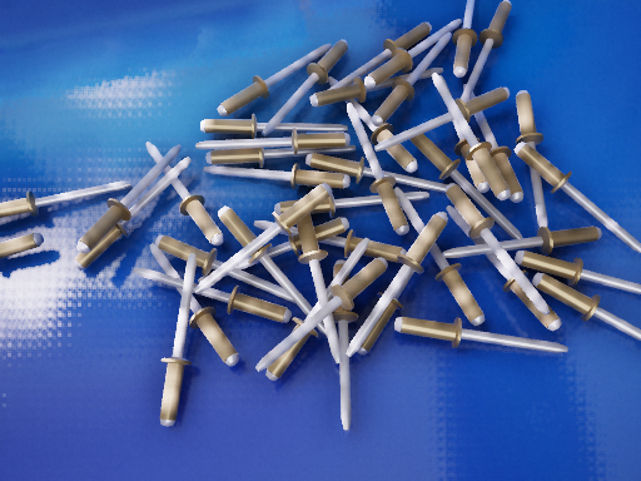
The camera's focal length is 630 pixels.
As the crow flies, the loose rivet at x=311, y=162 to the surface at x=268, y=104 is 2.9 cm.
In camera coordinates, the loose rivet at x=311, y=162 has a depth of 17.1 cm.
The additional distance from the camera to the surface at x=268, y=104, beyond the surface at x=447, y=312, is 2.9 cm.
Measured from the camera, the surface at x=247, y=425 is 15.1 cm away.
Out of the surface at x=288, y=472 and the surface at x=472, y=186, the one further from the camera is the surface at x=472, y=186.
